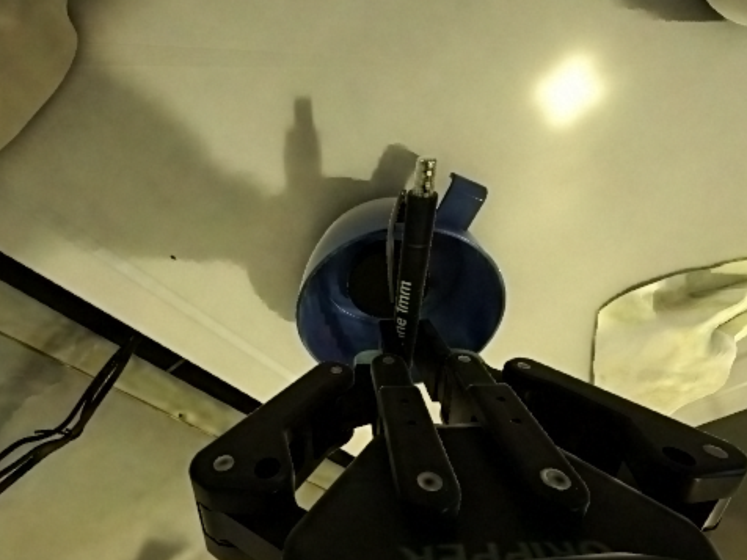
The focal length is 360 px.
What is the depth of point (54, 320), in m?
0.316
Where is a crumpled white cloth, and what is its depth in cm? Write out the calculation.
Location: (666, 339)
Edge pixels: (663, 279), (706, 395)
Span in pixels = sqrt((706 - 663)^2 + (395 - 279)^2) = 124 px
Real span ≈ 8.3 cm
Distance from the camera = focal length * real span / span in pixels = 360 * 8.3 / 124 = 24.1 cm
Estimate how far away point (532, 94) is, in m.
0.168
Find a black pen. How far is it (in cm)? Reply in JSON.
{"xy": [421, 232], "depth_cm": 12.7}
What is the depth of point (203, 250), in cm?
21.5
